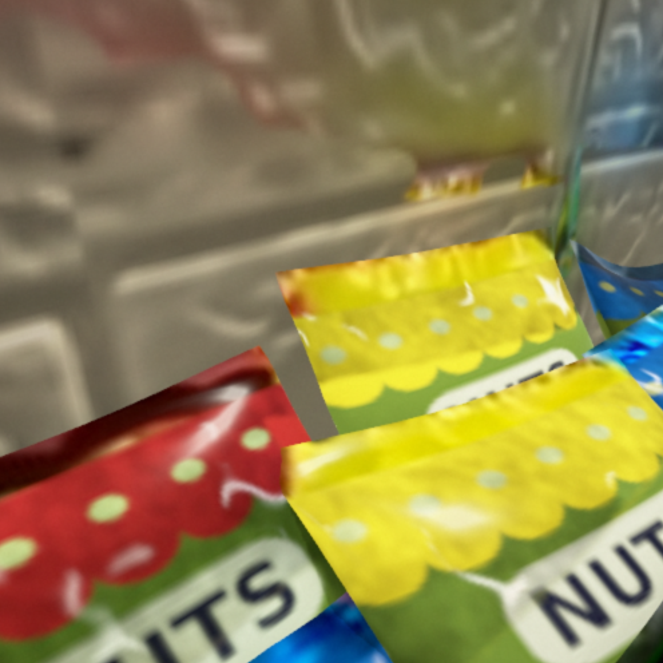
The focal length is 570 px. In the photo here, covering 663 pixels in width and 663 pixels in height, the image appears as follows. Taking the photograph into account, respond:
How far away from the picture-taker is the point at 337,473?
0.305ft

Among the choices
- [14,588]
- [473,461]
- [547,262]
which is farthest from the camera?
[547,262]

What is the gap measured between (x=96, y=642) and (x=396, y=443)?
0.052 metres

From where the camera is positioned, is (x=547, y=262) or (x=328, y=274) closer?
(x=328, y=274)

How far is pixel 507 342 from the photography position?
0.395 ft

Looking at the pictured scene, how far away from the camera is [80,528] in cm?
7.7

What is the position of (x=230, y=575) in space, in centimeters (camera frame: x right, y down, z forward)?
(-1.4, 3.4, 8.2)

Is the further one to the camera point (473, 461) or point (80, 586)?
point (473, 461)

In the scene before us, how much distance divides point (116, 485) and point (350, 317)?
0.159ft

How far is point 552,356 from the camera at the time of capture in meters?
0.125

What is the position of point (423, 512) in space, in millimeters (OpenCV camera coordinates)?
(14, 28, 88)

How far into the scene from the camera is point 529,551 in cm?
8.6

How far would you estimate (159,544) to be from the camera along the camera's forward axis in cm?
8.0

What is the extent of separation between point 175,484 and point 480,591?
4.6cm

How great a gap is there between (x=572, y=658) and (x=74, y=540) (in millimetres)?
69

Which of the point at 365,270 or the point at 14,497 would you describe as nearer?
the point at 14,497

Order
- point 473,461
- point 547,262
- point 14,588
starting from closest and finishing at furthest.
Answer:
point 14,588 → point 473,461 → point 547,262

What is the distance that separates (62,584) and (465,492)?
0.058 m

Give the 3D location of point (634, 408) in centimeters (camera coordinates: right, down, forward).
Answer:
(5.9, 1.5, 11.1)

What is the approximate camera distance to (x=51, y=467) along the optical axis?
8.2 cm

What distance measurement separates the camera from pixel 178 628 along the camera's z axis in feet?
0.252

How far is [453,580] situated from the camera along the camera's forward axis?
83mm

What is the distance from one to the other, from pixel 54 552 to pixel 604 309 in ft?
0.437
